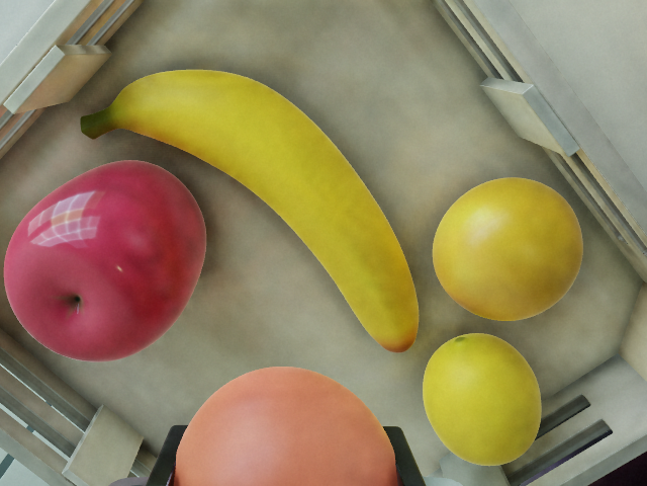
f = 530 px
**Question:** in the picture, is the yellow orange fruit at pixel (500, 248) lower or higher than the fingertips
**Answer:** higher

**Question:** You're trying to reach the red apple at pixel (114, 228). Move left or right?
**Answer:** left

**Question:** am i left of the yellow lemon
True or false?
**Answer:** true

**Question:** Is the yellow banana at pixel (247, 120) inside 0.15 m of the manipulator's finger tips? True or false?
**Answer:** true

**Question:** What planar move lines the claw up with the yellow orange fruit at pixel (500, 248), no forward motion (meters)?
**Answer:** right 0.083 m and up 0.066 m

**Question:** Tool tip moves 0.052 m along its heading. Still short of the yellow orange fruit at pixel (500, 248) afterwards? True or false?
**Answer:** false

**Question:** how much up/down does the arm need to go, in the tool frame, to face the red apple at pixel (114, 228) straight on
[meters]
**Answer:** up 0.075 m

